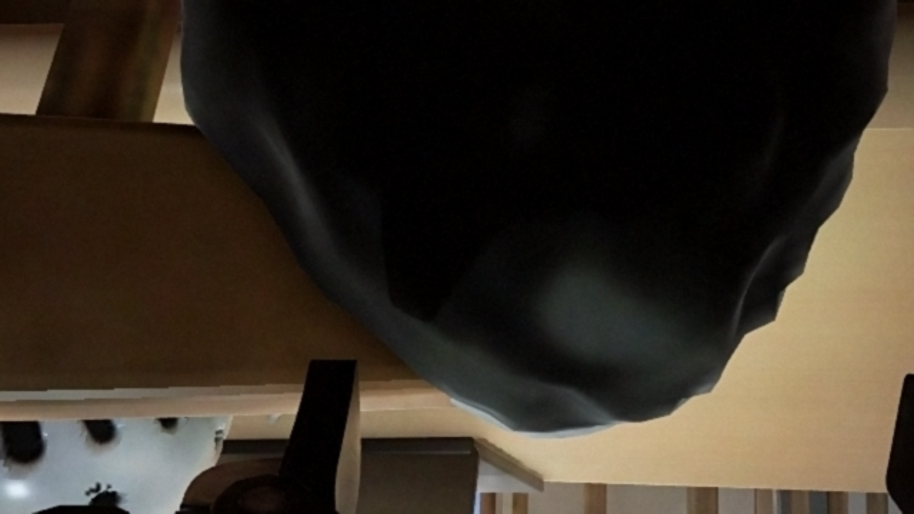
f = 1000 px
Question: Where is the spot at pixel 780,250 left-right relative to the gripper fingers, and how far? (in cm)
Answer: Right 3.3 centimeters

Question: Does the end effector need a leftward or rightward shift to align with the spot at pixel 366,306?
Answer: Left

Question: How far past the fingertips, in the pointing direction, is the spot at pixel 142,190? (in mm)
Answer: 44 millimeters

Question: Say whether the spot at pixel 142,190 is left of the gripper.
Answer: Yes

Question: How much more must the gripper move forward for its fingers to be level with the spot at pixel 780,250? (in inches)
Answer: 0.7 inches

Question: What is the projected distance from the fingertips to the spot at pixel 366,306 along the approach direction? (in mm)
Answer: 23 millimeters

